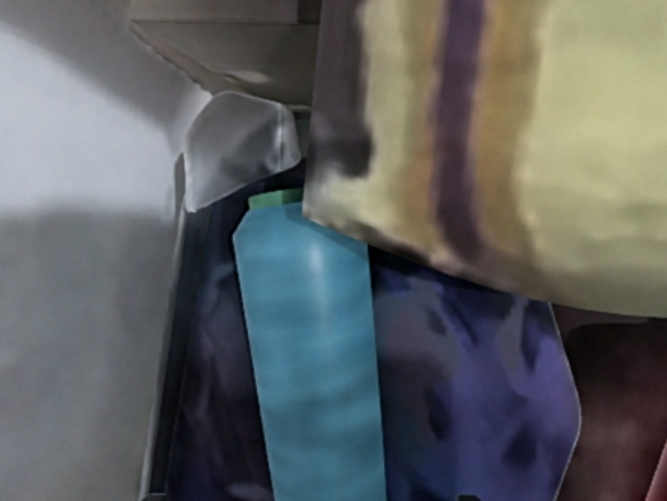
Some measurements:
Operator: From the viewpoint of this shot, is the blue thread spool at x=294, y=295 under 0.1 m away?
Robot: No.
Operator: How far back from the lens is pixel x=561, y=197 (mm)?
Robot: Approximately 92 mm.
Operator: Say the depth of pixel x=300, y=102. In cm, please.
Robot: Approximately 22.7 cm.
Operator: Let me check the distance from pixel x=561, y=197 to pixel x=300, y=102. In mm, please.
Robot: Approximately 171 mm.
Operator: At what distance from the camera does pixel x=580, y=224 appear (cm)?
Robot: Approximately 9.4 cm.
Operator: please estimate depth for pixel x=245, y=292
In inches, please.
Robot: Approximately 5.8 in.
